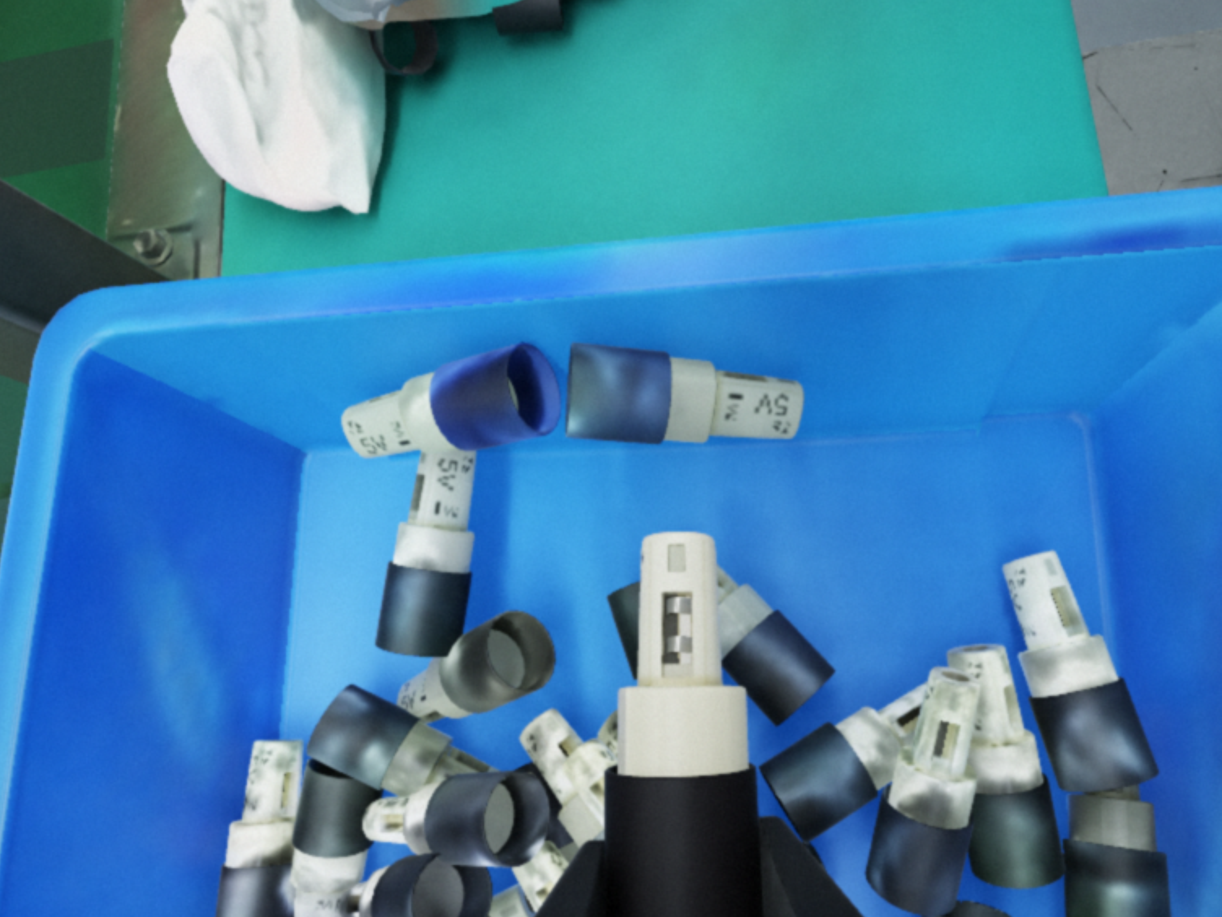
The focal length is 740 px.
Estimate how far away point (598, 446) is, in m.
0.230
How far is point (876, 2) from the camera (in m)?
0.247
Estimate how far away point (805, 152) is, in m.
0.242
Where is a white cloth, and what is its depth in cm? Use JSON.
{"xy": [299, 83], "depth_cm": 24.7}
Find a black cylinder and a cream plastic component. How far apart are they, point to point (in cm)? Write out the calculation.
Black cylinder: pixel (657, 843), depth ≈ 9.6 cm
Cream plastic component: pixel (675, 665), depth ≈ 10.7 cm
Offset across the image ≈ 2.1 cm
Depth offset = 10.7 − 9.6 = 1.1 cm
Straight-line distance = √(offset across the image² + depth offset²) = √(2.1² + 1.1²) = 2.4 cm
